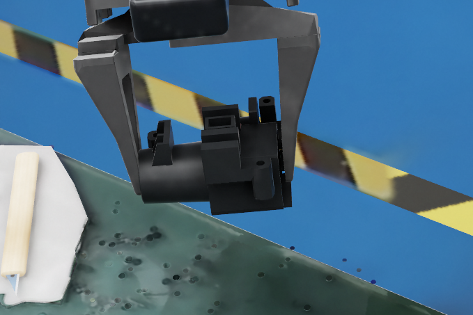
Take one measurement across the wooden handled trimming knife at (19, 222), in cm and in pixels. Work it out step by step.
True size ≈ 1.5 cm
Endpoints: (7, 221), (31, 224)
Size in the image = √((31 - 7)² + (224 - 221)²) = 24 px
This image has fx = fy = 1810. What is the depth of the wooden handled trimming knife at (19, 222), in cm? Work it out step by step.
Depth = focal length · true size / size in the image = 1810 · 1.5 / 24 = 113.1 cm
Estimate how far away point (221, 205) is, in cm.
89.9
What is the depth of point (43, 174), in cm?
114.8
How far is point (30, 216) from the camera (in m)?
1.116
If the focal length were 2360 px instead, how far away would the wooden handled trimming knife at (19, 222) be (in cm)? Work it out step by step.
Depth = focal length · true size / size in the image = 2360 · 1.5 / 24 = 147.5 cm
